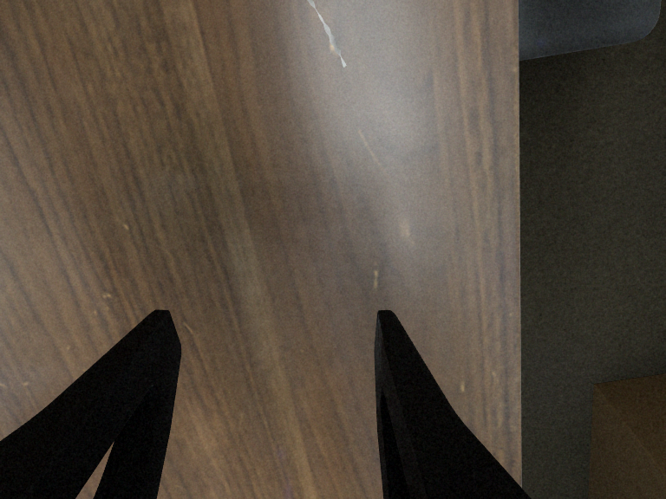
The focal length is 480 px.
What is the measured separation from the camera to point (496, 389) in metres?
0.227

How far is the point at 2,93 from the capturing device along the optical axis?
17.1 centimetres

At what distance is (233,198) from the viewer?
0.615 ft

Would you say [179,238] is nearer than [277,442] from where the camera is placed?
Yes

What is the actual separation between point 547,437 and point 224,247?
1477mm

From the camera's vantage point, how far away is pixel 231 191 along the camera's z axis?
0.186 m

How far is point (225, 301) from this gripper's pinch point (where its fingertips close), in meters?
0.107

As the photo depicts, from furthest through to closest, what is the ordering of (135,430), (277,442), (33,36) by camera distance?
(277,442) > (33,36) > (135,430)

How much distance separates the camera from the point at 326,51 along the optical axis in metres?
0.167

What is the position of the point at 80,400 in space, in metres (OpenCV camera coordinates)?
(-0.037, 0.022, 0.071)

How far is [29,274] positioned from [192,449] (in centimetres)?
11.3

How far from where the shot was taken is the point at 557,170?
107.6cm

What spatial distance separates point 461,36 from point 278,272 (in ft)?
0.368

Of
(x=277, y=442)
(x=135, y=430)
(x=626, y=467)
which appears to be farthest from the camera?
(x=626, y=467)

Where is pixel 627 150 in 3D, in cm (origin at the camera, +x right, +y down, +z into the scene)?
(65.1, -22.0, 106.1)

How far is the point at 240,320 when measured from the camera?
0.209 metres

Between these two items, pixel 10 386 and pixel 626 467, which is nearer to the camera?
pixel 10 386

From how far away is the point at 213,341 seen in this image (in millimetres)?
214

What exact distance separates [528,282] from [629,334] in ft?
1.079

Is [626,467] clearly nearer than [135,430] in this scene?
No

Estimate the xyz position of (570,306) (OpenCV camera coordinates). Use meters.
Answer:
(0.602, 0.144, 1.218)

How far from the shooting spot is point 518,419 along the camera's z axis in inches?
9.22

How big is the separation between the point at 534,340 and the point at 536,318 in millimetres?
69

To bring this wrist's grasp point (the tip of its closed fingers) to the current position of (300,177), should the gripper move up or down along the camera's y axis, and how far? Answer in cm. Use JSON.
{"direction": "up", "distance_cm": 4.5}

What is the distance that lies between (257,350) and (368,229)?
76 mm

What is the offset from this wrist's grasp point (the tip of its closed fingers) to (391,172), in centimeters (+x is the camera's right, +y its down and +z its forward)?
(3.5, -4.7, 8.0)

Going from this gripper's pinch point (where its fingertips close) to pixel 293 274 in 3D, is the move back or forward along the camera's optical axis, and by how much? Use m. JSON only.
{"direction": "forward", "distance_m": 0.097}
